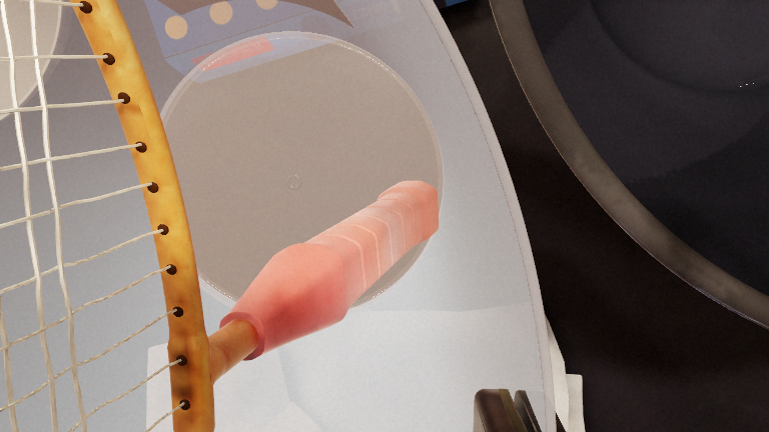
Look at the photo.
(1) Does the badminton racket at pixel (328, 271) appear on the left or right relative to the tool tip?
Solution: left
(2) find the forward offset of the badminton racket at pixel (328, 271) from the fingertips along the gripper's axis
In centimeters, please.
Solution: approx. 7 centimeters
